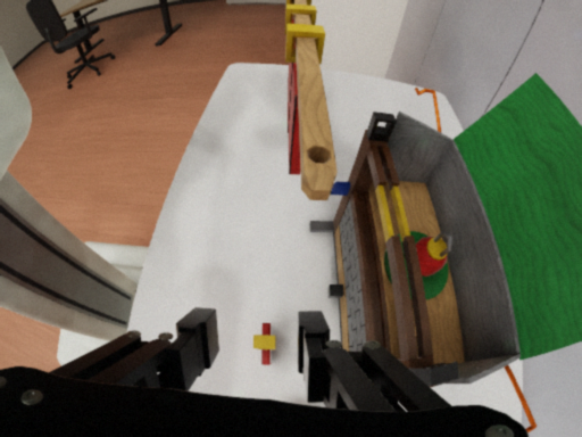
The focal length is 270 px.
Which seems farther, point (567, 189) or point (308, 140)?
point (567, 189)

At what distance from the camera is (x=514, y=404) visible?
240mm

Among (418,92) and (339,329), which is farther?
(339,329)

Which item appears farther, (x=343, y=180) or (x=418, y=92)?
(x=343, y=180)

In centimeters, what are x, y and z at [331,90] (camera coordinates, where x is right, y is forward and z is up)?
(9.3, 56.3, 29.3)

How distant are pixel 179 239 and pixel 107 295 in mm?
387

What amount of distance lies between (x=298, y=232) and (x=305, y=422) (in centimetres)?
34.7

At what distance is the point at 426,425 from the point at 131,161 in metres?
1.718

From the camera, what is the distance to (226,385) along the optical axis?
0.269m

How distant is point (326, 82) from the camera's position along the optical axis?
580 mm

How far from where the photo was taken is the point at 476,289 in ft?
0.628

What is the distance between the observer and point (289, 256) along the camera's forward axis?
0.358 m

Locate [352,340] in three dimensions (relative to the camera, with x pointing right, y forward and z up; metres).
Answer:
(0.065, 0.255, -0.127)

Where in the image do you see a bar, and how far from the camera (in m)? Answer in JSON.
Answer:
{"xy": [319, 138], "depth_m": 0.076}

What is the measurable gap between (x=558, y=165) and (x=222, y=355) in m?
0.389

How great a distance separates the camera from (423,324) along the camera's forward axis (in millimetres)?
145

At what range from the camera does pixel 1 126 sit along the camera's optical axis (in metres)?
0.126

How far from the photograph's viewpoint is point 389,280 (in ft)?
0.754

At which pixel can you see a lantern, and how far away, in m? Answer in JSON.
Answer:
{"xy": [432, 261], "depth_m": 0.201}
